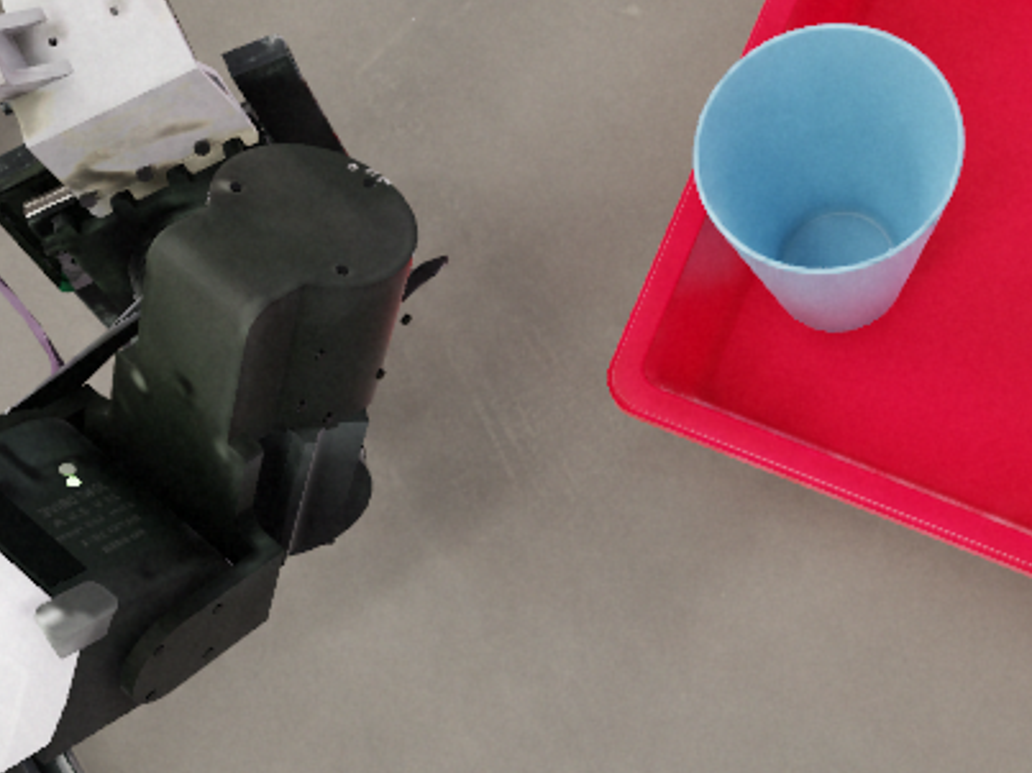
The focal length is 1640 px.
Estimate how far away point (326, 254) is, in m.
0.433
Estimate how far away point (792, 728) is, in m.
0.659
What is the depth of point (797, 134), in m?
0.615
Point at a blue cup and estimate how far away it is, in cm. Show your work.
Pixel: (846, 106)
Edges: (762, 281), (886, 33)
Size in pixels = sqrt((886 - 762)^2 + (281 - 33)^2) = 277 px
Actual size ≈ 9.2 cm
Distance from the camera = focal length * actual size / size in pixels = 1640 * 9.2 / 277 = 54.5 cm
